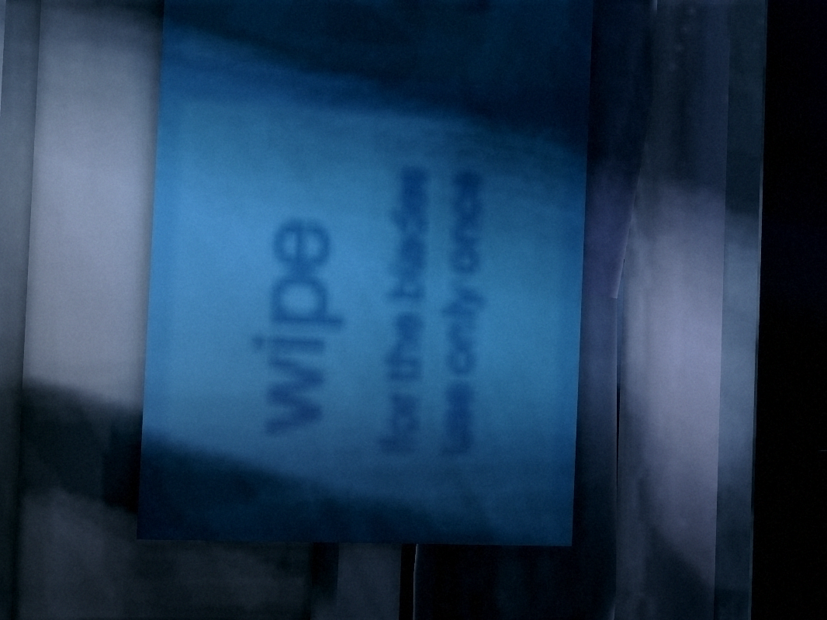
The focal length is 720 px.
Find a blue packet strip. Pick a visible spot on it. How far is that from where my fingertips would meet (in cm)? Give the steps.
Where the fingertips would meet: pixel (367, 371), depth ≈ 9.4 cm
Blue packet strip: pixel (443, 232), depth ≈ 8.5 cm
Ahead = object depth - fingertip depth = 8.5 - 9.4 = -0.9 cm
Right of the fingertips ≈ 0.8 cm
Down from the fingertips ≈ -1.7 cm
Distance = √(ahead² + right² + down²) = √((-0.9)² + 0.8² + (-1.7)²) = 2.1 cm
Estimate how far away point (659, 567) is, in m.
0.098
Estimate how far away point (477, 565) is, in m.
0.088
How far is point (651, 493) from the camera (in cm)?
10.1
